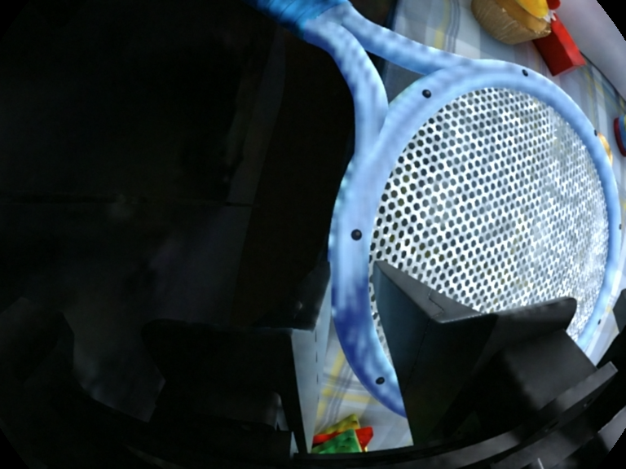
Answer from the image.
Find the distance between the spot at [506, 79] and the camera. Tell me briefly.
About 8.9cm.

Estimate how far from the lens the yellow triangle located at [354, 424] is. Tell me briefly.
Close to 14.3cm.

If I drew a straight line from the yellow triangle located at [354, 424] to the spot at [359, 326], how long would it be? Tell me briefly.
That's roughly 10.3cm.

